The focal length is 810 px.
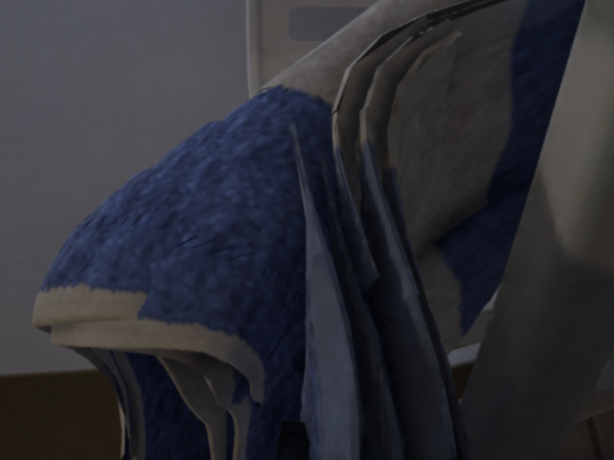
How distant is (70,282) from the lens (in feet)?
0.61

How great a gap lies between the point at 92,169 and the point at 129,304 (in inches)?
44.56

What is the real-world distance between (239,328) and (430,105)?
67 mm

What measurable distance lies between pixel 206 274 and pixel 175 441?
117 millimetres

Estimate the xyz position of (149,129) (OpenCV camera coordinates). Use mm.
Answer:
(-251, -161, 1296)

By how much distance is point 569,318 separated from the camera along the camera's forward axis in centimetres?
17.8

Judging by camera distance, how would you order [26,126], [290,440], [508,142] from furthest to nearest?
[26,126], [508,142], [290,440]

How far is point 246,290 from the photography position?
17.3 cm

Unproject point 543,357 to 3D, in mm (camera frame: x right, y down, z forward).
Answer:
(55, 30, 187)

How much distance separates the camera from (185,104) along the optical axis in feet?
4.33

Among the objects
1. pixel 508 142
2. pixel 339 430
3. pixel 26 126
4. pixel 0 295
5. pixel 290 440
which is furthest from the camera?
pixel 26 126

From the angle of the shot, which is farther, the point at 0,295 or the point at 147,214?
the point at 0,295

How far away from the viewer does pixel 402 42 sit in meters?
0.17

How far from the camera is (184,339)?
0.17 metres

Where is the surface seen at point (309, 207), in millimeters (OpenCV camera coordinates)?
(1, -4, 153)

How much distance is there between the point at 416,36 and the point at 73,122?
117.9 centimetres

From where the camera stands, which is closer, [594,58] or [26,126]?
[594,58]

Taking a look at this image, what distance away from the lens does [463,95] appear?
0.20 meters

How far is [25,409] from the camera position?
6.151ft

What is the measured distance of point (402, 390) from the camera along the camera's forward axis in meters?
0.16

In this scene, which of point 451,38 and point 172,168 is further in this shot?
point 172,168

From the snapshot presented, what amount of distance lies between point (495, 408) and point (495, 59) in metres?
0.09
